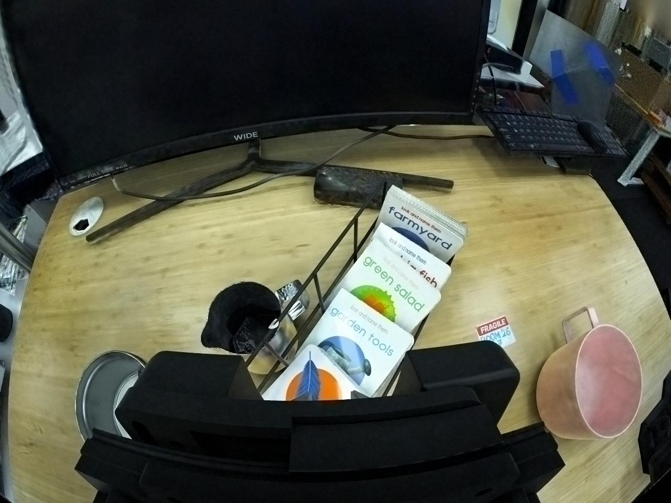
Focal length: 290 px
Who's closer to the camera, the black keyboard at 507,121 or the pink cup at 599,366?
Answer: The pink cup.
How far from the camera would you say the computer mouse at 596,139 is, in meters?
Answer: 0.404 meters.
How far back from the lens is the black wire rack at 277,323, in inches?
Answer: 8.2 inches.
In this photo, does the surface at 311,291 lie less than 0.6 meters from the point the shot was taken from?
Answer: Yes.
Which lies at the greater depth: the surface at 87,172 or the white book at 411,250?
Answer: The surface at 87,172.
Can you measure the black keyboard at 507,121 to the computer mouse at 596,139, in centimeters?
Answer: 23.3 centimeters.
